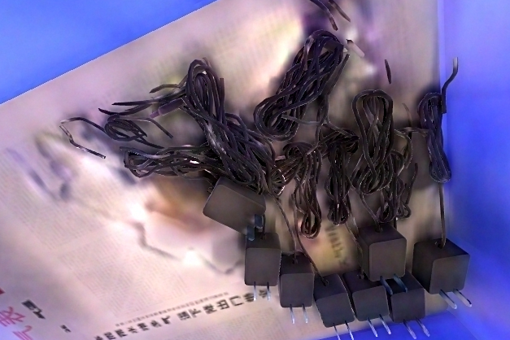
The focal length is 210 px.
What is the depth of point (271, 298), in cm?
24.9
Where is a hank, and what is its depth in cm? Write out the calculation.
Location: (328, 44)
Opposite edges: (285, 75), (316, 98)
Size in the image = √((316 − 285)² + (98 − 75)²) = 39 px
Physical size ≈ 2.9 cm
Distance = focal length × physical size / size in the image = 210 × 2.9 / 39 = 15.6 cm
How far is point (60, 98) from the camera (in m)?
0.169
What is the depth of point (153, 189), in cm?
19.8
